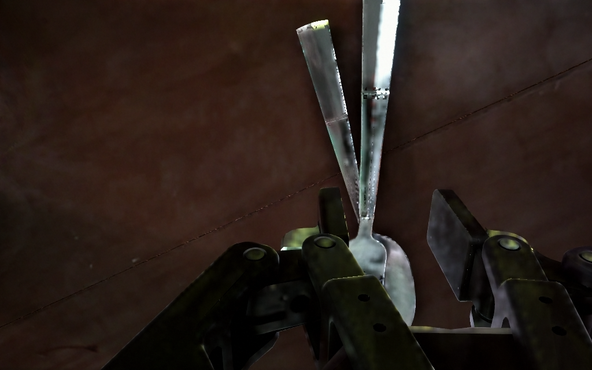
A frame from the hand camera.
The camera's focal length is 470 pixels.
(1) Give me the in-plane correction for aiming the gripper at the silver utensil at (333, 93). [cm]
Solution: left 1.3 centimeters, then up 2.9 centimeters
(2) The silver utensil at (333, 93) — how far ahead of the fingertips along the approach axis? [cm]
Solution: approx. 6.6 centimeters
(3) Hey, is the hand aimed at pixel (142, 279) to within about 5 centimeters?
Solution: no
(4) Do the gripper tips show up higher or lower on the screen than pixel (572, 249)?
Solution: higher
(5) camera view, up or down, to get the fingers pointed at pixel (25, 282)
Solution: down
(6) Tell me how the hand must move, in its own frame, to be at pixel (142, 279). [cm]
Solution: left 11.3 centimeters, then down 7.0 centimeters, then forward 6.0 centimeters
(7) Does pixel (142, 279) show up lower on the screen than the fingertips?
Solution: yes
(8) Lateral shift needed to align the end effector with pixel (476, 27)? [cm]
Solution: right 5.3 centimeters
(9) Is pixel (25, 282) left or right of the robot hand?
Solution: left
